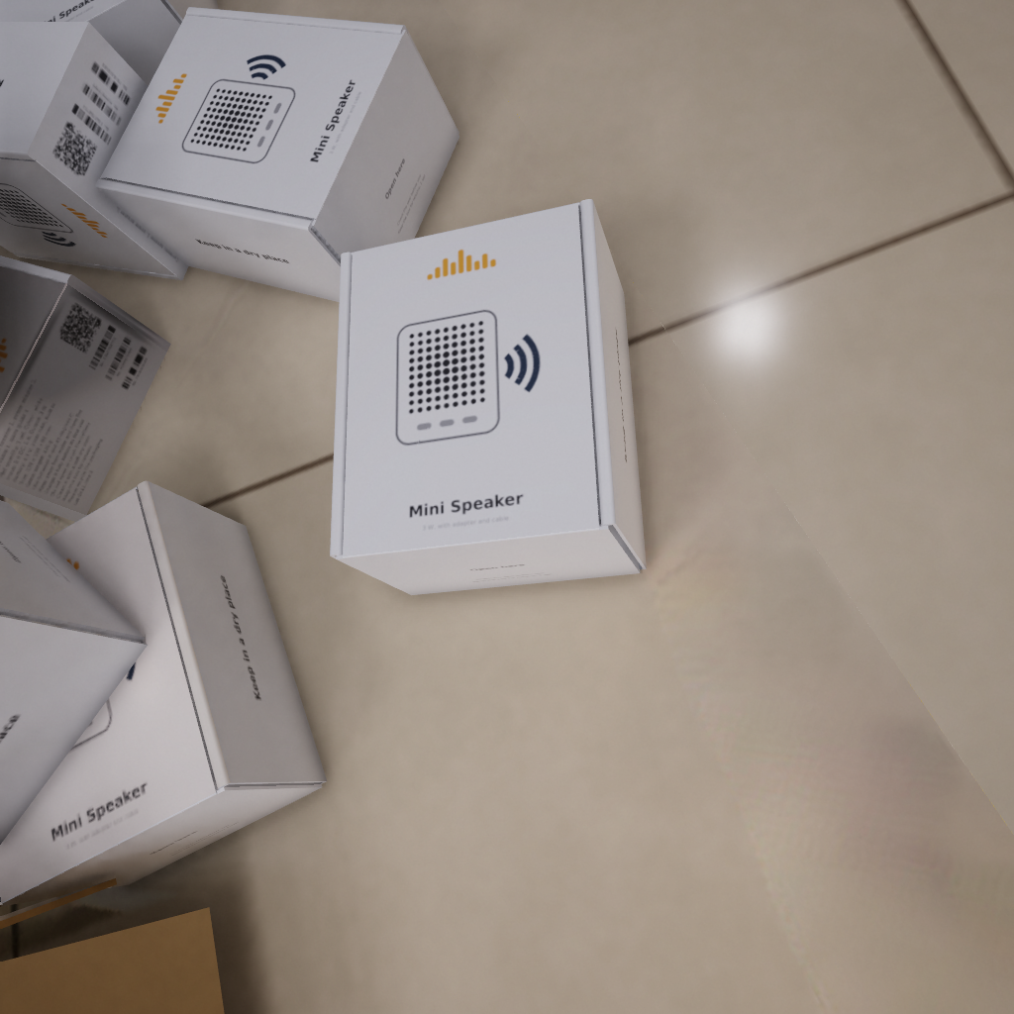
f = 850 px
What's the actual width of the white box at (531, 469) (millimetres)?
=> 143 mm
